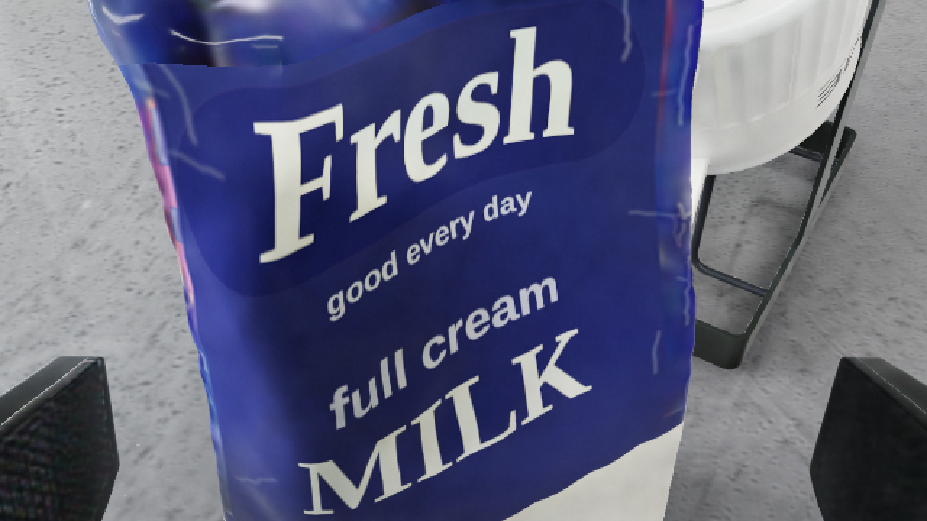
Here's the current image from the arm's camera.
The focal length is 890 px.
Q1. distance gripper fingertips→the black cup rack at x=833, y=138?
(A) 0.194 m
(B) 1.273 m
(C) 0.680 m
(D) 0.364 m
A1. A

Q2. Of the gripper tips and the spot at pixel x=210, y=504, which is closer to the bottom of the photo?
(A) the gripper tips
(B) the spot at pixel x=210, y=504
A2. B

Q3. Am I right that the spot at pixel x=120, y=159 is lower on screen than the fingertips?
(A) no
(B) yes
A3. A

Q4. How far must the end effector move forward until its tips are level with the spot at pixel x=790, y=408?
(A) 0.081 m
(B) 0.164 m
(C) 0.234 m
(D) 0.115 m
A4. D

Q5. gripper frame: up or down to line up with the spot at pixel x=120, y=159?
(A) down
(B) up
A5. A

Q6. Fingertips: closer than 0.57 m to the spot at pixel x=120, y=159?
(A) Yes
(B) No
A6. A

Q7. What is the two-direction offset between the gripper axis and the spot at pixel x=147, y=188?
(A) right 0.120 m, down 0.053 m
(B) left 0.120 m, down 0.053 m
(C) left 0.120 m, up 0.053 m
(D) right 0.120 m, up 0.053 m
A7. B

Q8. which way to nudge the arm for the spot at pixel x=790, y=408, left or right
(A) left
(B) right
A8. B

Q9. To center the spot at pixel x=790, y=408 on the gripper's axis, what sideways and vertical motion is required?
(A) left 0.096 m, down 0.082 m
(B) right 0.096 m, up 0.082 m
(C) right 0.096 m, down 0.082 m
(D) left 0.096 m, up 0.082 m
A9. C

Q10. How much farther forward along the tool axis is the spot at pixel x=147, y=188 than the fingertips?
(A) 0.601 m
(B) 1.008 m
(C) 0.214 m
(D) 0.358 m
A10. C

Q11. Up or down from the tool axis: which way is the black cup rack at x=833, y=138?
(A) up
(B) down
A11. B

